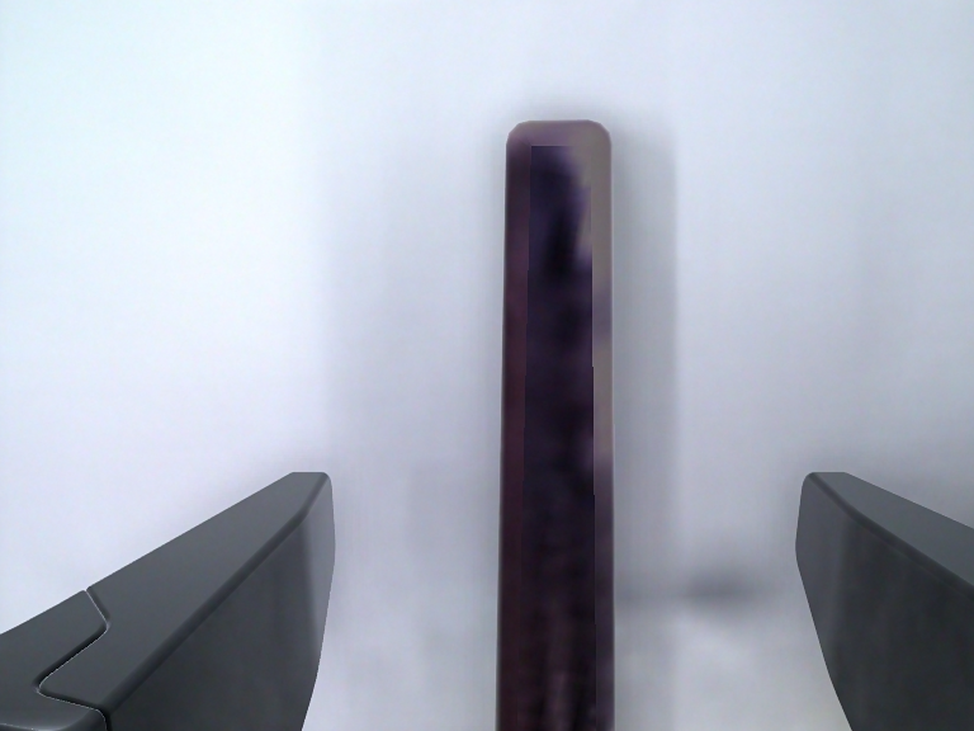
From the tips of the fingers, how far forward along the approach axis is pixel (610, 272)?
Approx. 0.005 metres.

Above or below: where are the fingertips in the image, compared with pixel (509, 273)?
Below.

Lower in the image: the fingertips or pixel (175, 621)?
Pixel (175, 621).

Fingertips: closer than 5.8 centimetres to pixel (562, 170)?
Yep.

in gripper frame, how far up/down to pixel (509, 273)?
0.026 metres up.

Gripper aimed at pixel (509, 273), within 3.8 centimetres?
Yep.

